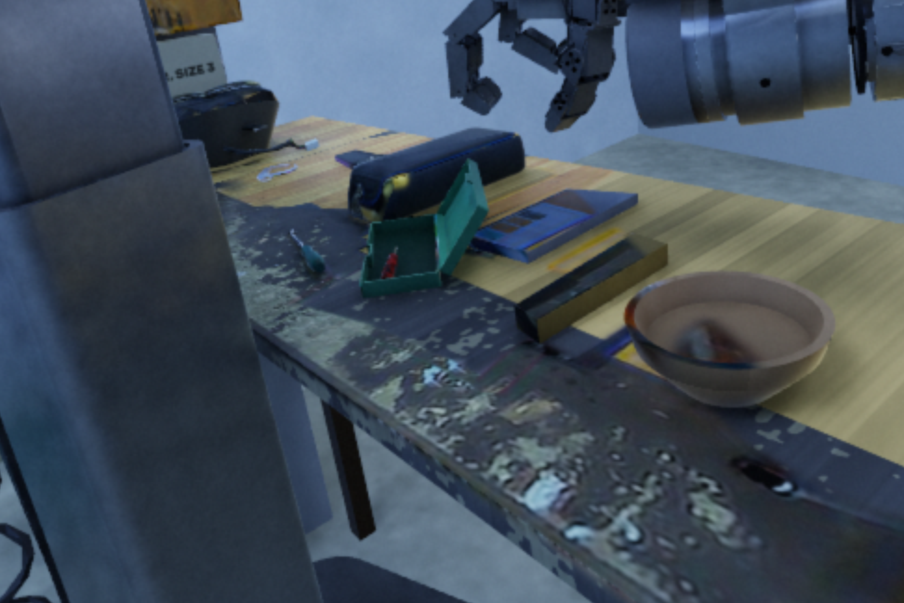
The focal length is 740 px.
How wide does the round brown container measure? (in inches) Round it.
4 inches
